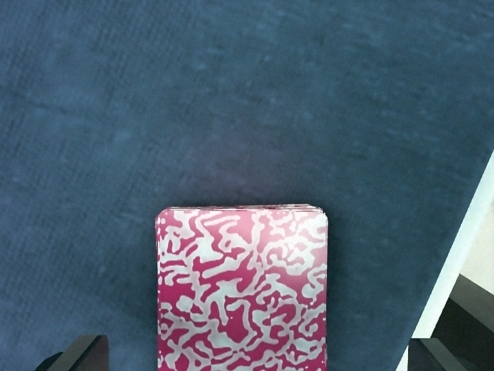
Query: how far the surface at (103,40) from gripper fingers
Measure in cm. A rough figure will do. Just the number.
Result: 13
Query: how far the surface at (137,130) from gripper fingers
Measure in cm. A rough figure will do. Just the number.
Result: 9
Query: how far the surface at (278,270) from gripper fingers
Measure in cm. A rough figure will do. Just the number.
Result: 3
